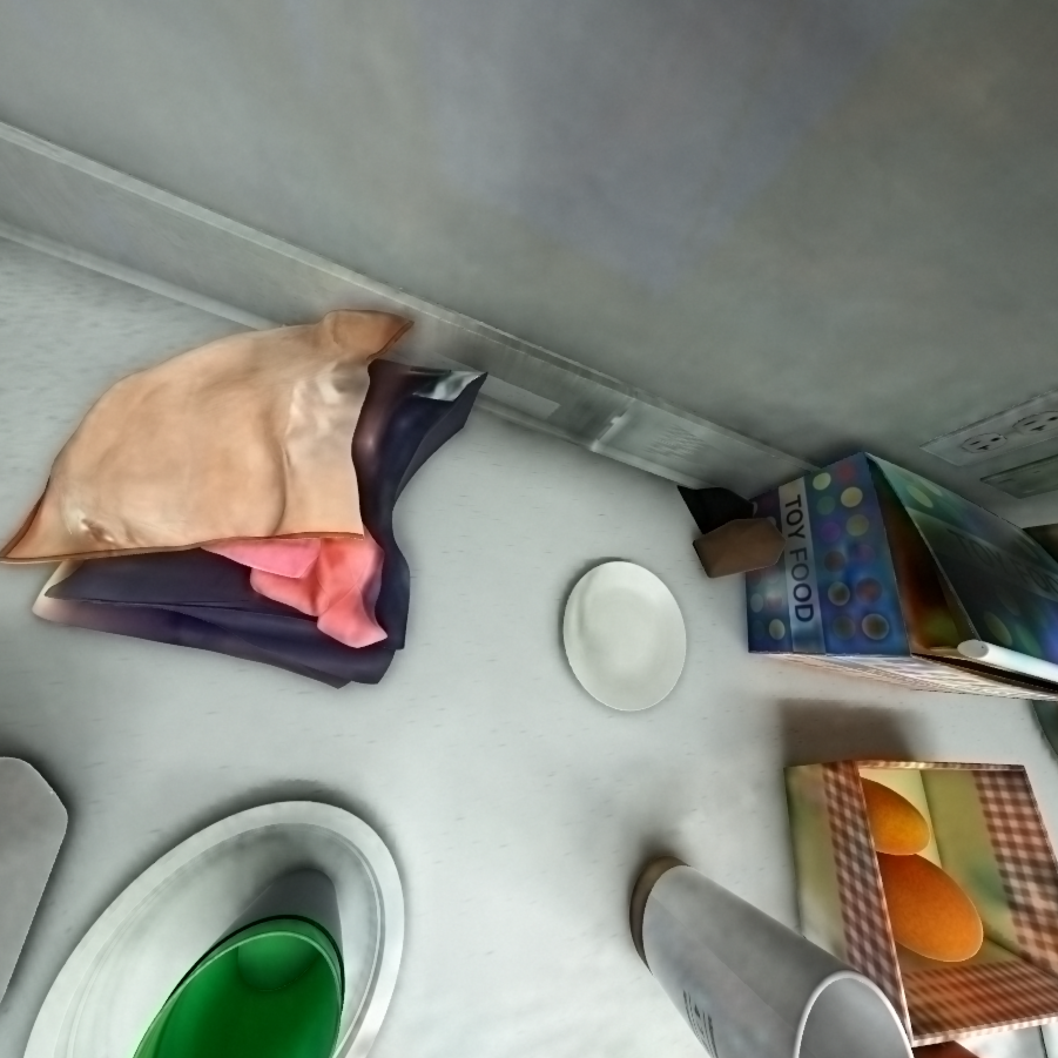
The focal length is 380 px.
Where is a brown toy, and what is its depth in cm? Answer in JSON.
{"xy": [756, 550], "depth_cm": 41.4}
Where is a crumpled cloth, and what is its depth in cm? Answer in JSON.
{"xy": [276, 390], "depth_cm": 29.6}
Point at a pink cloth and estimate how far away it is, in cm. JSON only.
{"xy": [308, 574], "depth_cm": 29.8}
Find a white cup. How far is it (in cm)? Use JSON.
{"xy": [746, 969], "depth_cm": 22.4}
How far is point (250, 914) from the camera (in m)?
0.201
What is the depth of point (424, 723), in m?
0.316
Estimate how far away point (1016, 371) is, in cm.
31.5
